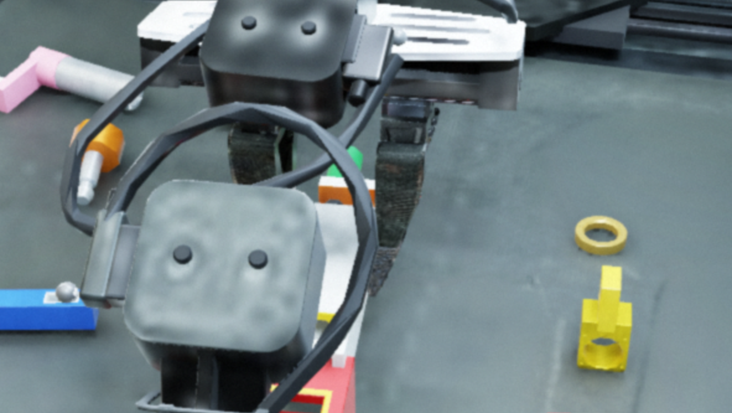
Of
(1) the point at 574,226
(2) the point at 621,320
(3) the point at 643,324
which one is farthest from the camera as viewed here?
(1) the point at 574,226

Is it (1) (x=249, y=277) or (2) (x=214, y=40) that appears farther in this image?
(2) (x=214, y=40)

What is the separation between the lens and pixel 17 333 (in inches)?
25.71

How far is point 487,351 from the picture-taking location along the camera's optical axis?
64.2 cm

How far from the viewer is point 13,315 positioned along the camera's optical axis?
2.108 feet

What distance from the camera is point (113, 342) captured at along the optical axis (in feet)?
2.124

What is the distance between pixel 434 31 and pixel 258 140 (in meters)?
0.081

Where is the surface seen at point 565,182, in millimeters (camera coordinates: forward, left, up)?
(748, -103, 12)

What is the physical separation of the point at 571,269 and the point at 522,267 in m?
0.024

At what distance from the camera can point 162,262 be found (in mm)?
377

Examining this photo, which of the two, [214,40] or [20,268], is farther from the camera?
[20,268]

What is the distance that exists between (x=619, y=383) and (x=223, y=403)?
289 millimetres

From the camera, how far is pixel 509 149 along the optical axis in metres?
0.774

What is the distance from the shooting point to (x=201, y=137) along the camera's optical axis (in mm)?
785

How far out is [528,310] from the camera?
0.665 meters

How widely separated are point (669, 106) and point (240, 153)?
328mm

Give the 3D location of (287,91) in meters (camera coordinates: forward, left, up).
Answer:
(0.464, 0.025, 0.037)
